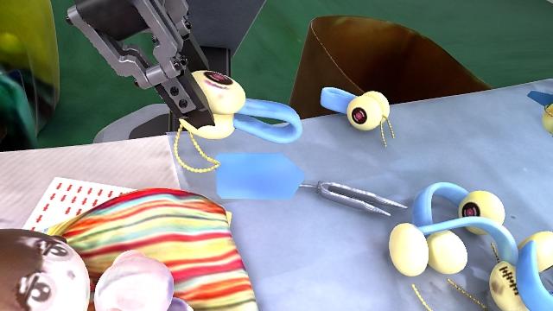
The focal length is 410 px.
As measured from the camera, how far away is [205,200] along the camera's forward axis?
0.352m

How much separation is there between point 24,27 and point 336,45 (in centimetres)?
89.2

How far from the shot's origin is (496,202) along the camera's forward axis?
388mm

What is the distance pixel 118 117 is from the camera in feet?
4.921

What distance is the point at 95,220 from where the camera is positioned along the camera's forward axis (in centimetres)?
31.4

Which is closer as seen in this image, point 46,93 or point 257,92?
point 46,93

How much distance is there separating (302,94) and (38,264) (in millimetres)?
975

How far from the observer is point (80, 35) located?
1867mm

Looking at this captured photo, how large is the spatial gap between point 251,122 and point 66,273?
0.151 metres

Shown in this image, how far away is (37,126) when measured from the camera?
4.356ft

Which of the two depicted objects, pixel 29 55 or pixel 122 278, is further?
pixel 29 55

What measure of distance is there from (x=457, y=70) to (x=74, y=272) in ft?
3.657

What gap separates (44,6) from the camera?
1.276m

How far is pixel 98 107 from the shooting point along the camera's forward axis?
59.74 inches

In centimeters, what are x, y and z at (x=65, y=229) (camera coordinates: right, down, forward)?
(-15.8, 5.5, 30.9)

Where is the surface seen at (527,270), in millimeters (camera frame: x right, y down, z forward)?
(191, 88, 314)

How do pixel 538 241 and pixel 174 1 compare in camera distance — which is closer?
pixel 174 1
